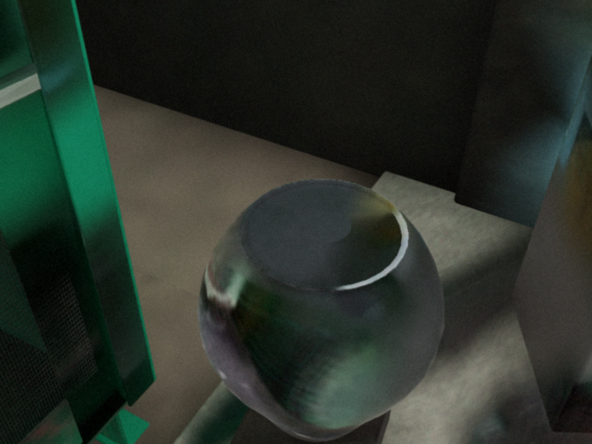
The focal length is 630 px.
Taking depth into account, the point at (330, 409) and the point at (292, 297) are 8 cm apart.
The camera's distance to the point at (330, 409) comes out to 41 cm.
Between the point at (162, 211) and the point at (292, 297), the one lying at greater depth is the point at (162, 211).
The photo places the point at (319, 333) at a depth of 39 cm.
From where the picture was taken, the point at (235, 161) is about 103 cm away.
From the camera's viewpoint, the closer of the point at (378, 370) and the point at (228, 217) is the point at (378, 370).
